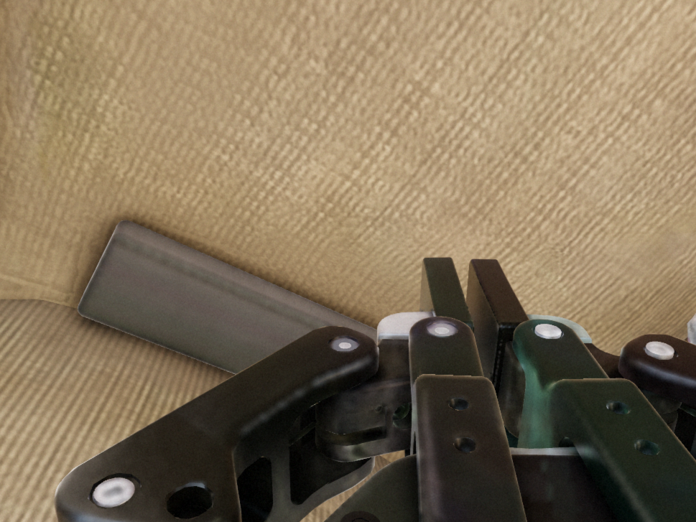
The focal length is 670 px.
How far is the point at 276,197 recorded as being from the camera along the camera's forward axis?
28.4 cm

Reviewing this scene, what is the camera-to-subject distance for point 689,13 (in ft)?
0.757

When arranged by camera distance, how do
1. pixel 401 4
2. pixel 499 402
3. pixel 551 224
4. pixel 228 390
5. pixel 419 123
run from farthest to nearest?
pixel 551 224, pixel 419 123, pixel 401 4, pixel 499 402, pixel 228 390

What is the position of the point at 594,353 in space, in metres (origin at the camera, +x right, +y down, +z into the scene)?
(0.047, 0.018, 0.128)

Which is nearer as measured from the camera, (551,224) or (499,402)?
(499,402)

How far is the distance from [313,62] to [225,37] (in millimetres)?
32

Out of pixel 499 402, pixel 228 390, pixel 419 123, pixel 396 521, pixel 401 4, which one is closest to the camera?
pixel 396 521

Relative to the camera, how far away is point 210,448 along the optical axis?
0.299ft

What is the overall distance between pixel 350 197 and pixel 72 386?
0.138 metres

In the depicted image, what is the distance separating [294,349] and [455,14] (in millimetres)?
160

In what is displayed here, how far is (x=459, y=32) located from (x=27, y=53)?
156 mm

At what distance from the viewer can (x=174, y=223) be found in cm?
29.7

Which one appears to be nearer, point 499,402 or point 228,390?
point 228,390

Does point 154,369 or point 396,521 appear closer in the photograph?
point 396,521

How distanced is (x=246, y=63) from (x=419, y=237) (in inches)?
4.05

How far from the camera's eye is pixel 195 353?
320mm

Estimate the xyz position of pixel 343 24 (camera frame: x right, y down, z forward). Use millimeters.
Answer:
(-2, -83, 235)

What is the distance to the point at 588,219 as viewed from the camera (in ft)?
0.918

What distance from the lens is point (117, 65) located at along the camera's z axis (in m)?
0.246

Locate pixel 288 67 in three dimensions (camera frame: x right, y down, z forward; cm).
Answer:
(-2.2, -7.1, 24.5)

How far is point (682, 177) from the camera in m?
0.270

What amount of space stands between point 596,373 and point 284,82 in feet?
0.571

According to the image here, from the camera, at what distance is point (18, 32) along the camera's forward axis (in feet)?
0.788
